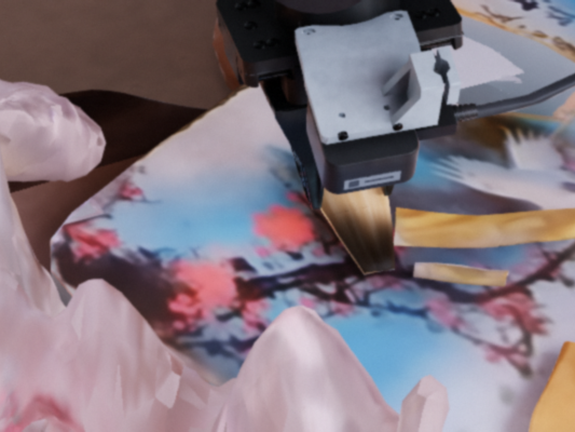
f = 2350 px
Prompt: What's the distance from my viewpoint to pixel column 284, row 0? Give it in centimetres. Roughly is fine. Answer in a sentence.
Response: Measured from the camera, pixel column 284, row 0 is 96 cm away.

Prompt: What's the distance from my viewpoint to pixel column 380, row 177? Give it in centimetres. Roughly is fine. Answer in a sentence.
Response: Measured from the camera, pixel column 380, row 177 is 101 cm away.

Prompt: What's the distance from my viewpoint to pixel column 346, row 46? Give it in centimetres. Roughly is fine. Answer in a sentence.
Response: Measured from the camera, pixel column 346, row 46 is 102 cm away.

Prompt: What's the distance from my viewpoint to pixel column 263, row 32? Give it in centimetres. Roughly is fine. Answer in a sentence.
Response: Measured from the camera, pixel column 263, row 32 is 106 cm away.

